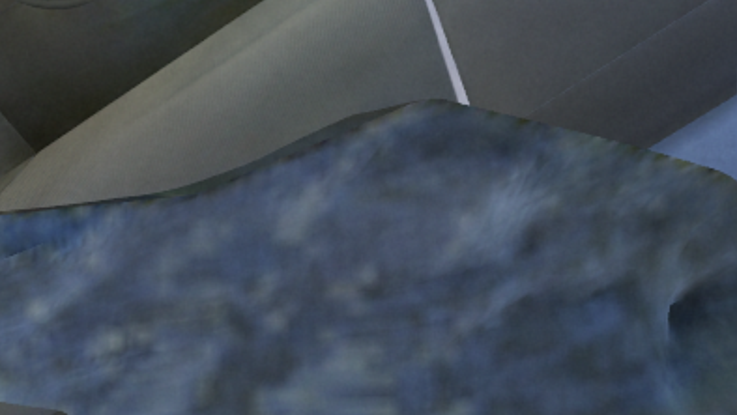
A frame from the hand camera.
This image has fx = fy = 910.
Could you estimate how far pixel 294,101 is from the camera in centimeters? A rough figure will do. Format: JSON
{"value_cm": 42}
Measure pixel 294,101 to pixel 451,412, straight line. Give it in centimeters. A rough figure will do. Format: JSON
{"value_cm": 36}
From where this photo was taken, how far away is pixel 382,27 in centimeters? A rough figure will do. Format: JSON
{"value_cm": 44}
